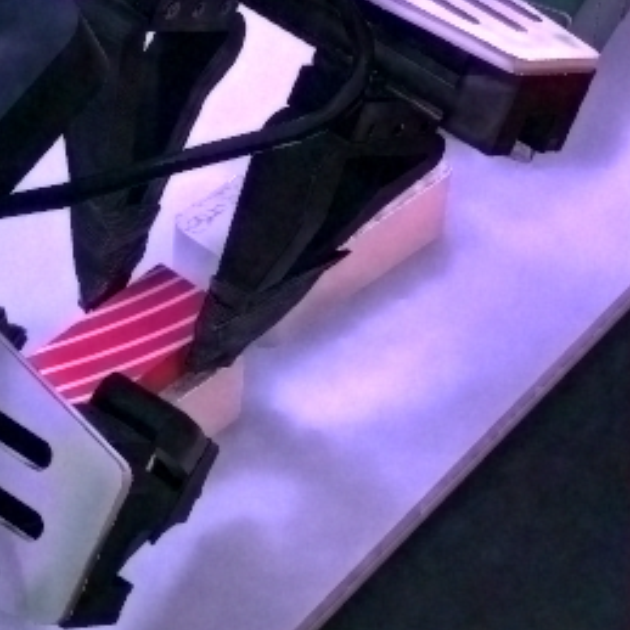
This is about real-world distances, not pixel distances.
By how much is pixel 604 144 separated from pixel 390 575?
17.0 centimetres

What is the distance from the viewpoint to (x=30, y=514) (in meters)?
1.297

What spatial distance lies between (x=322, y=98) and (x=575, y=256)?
153mm

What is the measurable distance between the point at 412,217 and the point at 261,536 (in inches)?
4.45

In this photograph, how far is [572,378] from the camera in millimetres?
1476

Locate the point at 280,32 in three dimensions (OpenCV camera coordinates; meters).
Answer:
(-0.009, -0.076, 1.558)

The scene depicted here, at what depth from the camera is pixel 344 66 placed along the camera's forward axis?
1.364 metres

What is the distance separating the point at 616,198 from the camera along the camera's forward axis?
4.979 feet

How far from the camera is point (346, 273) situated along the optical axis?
1.472 m

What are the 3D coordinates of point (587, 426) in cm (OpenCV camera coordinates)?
(6.9, 2.8, 146.2)

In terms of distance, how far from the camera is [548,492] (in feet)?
4.735

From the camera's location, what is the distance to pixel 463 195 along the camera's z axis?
4.966 ft

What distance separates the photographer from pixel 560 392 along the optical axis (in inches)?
57.92

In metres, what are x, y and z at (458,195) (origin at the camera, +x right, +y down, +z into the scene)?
(0.038, -0.031, 1.513)

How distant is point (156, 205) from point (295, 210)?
0.224ft

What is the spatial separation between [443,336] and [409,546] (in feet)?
0.230

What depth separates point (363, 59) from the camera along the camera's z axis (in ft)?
4.208
